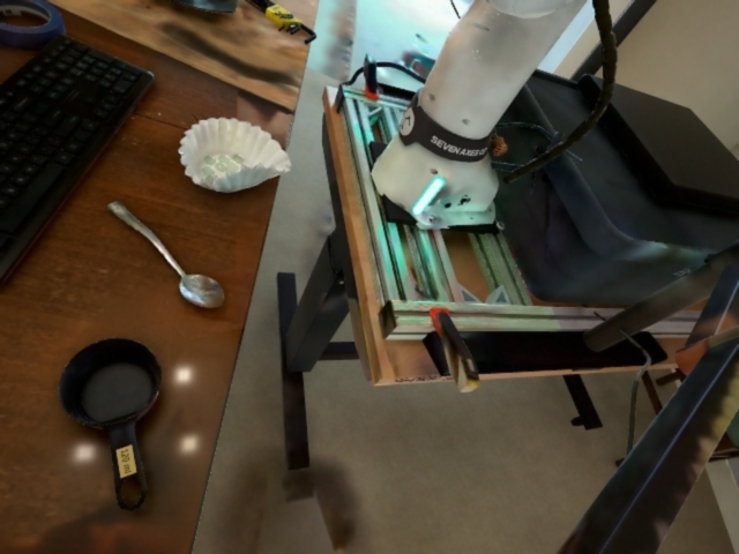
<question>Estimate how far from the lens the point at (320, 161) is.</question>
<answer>187.2 cm.</answer>
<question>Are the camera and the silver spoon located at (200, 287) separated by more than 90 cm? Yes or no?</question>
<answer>no</answer>
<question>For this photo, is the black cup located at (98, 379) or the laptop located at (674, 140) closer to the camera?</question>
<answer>the black cup</answer>
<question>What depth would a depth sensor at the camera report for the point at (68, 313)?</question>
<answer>The point at (68, 313) sits about 42.3 cm away.</answer>
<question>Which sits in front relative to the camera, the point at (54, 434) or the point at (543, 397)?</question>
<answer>the point at (54, 434)</answer>
